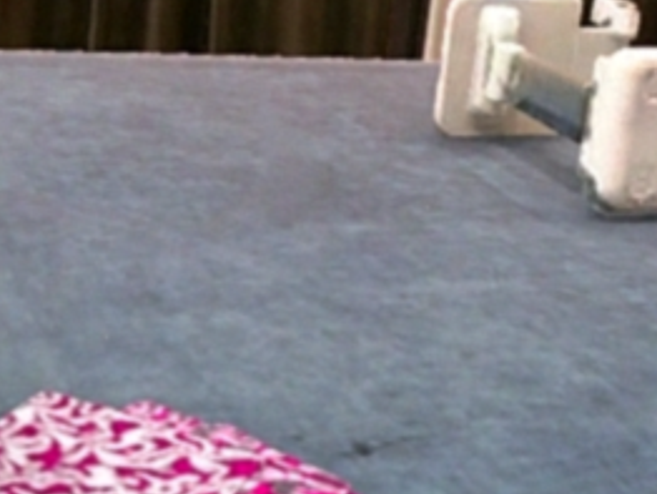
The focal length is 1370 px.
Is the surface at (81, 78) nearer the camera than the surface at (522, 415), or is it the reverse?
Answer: The surface at (522, 415).
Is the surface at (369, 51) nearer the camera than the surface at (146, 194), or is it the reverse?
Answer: The surface at (146, 194).
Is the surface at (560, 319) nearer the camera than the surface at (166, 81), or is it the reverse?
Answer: The surface at (560, 319).
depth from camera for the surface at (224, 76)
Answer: 655 millimeters.
